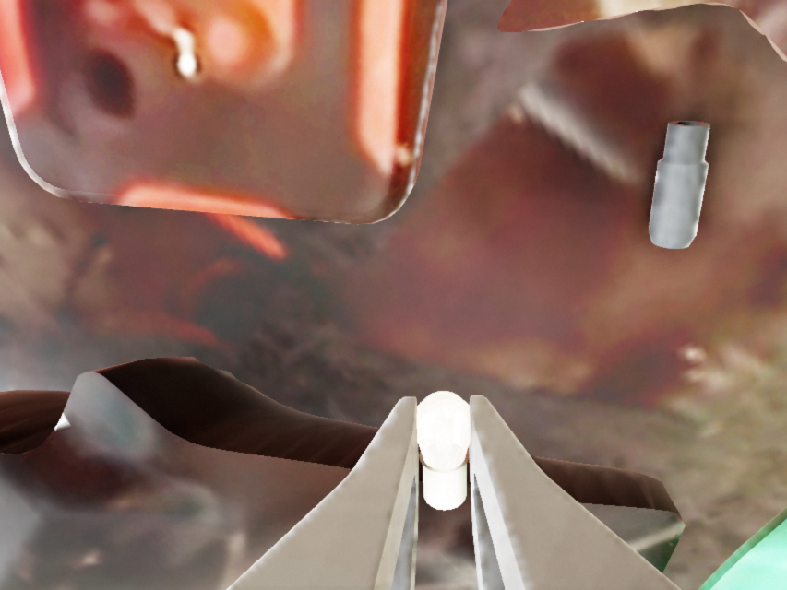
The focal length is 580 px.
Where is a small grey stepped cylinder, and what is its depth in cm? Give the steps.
Location: (687, 149)
Endpoints: (668, 248), (690, 120)
Apparent span = √((690 - 668)² + (248 - 120)²) = 130 px
True span ≈ 3.3 cm
Distance = focal length × true span / apparent span = 580 × 3.3 / 130 = 14.7 cm
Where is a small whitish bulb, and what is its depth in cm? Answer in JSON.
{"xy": [446, 431], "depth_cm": 11.0}
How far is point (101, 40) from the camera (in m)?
0.111
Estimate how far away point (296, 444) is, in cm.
13.5
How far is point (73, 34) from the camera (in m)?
0.112
